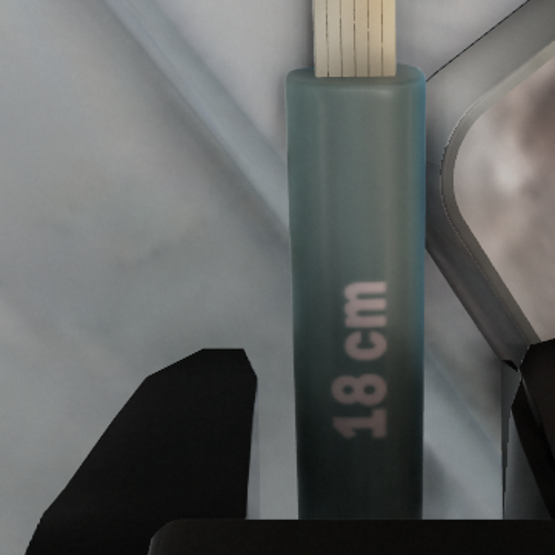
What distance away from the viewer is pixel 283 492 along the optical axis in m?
0.20

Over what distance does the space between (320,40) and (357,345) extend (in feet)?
0.10

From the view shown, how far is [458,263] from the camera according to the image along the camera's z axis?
11.8 cm

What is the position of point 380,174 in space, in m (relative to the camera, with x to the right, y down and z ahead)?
(0.010, -0.010, 0.108)

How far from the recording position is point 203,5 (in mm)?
108

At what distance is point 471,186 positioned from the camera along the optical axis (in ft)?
0.37

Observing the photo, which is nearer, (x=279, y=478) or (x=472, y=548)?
(x=472, y=548)

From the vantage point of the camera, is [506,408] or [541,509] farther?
[506,408]

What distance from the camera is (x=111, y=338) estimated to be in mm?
180

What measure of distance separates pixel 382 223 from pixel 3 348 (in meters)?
0.08

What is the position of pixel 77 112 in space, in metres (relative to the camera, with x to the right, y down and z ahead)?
(-0.029, -0.024, 0.167)

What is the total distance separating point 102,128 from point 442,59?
0.223 ft

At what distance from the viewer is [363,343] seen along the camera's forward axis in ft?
0.38

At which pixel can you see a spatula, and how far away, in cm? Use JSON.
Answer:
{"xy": [349, 437], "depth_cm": 11.9}

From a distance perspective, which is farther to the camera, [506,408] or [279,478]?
[279,478]

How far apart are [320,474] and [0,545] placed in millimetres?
81

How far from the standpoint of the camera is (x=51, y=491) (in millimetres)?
184

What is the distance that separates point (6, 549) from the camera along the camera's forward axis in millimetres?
185
